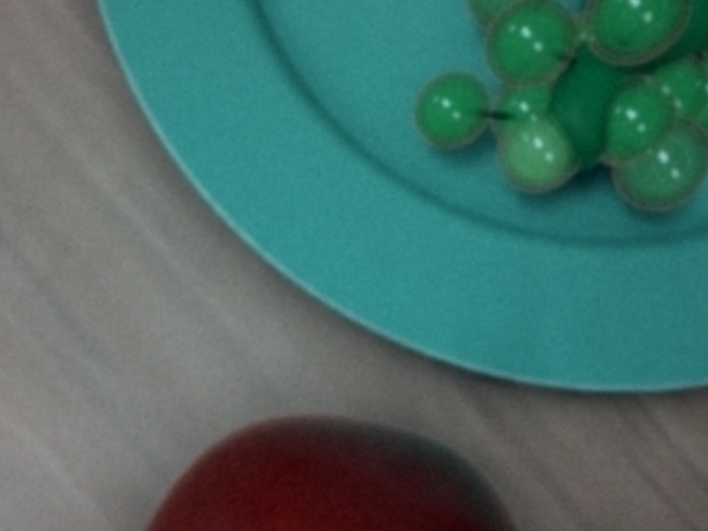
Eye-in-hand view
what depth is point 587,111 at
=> 13.4 cm
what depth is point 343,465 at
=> 8.4 cm
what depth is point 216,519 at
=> 7.7 cm
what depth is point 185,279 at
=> 14.8 cm
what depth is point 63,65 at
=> 15.4 cm
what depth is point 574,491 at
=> 14.8 cm
